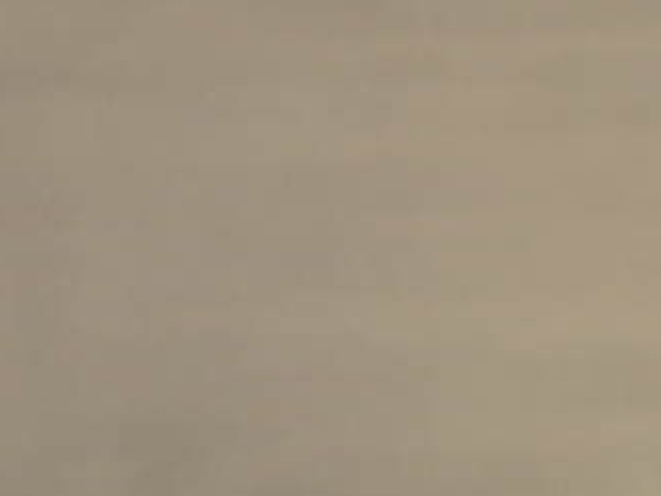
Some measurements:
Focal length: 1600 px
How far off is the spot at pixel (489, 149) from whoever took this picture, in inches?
7
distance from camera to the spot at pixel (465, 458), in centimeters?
19
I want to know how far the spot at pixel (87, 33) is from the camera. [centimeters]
17
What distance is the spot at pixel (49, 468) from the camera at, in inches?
7
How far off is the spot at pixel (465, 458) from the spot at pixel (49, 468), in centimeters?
5
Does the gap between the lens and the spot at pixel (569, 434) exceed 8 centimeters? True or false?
true
